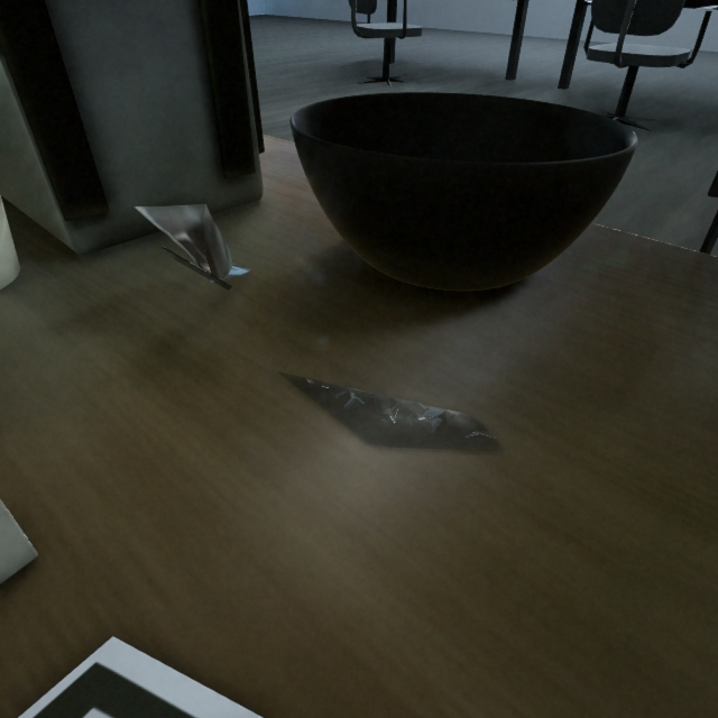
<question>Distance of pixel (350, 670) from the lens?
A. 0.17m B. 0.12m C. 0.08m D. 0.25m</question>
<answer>B</answer>
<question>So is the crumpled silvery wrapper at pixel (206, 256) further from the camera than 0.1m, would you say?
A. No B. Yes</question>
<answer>B</answer>
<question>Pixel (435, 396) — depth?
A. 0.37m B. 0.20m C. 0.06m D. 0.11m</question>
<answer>B</answer>
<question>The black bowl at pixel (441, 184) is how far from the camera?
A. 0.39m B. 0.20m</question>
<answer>B</answer>
